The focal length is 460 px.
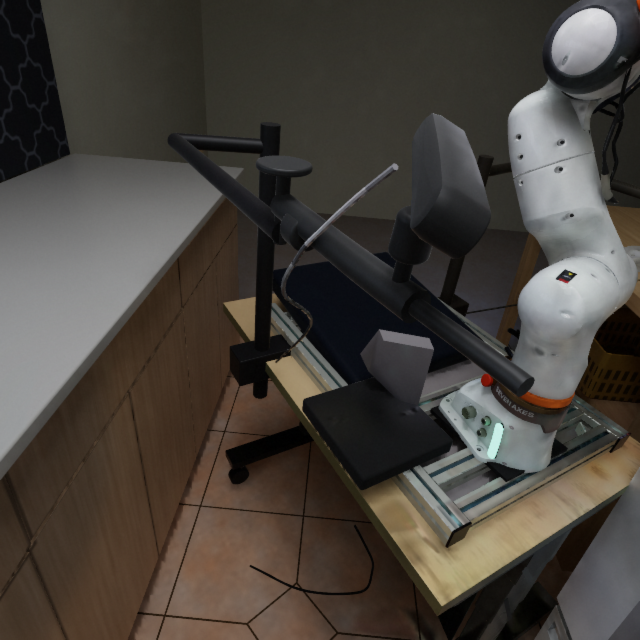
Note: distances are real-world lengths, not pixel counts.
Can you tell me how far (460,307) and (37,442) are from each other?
43.88 inches

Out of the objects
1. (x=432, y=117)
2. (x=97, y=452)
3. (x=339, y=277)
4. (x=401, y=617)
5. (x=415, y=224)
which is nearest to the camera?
(x=415, y=224)

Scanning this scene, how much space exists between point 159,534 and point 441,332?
1.294 metres

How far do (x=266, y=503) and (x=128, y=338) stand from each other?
0.918 m

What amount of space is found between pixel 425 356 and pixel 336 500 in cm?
102.4

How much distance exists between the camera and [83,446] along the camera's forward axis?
846 mm

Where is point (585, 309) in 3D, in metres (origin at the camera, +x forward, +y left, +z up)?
(0.611, -0.351, 0.014)

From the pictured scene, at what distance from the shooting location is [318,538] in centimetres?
153.9

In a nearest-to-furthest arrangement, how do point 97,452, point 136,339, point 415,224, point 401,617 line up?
point 415,224 → point 97,452 → point 136,339 → point 401,617

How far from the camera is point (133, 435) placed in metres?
1.070

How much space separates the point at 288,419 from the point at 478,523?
131.1 cm

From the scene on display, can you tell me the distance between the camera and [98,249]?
109.9 cm

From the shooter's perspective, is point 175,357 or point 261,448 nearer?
point 175,357

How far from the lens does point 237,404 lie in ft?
6.783

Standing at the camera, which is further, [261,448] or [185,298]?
[261,448]

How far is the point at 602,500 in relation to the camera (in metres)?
0.851

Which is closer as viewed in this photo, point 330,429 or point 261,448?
point 330,429

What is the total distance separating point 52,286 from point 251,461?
93.1 centimetres

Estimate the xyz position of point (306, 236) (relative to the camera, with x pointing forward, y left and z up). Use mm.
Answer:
(447, 13, 81)

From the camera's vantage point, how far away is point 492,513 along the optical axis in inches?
30.78

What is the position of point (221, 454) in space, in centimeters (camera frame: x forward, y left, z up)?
(181.5, 38.7, -52.9)

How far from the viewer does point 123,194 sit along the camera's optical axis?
1468 millimetres

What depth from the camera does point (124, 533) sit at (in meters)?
1.071
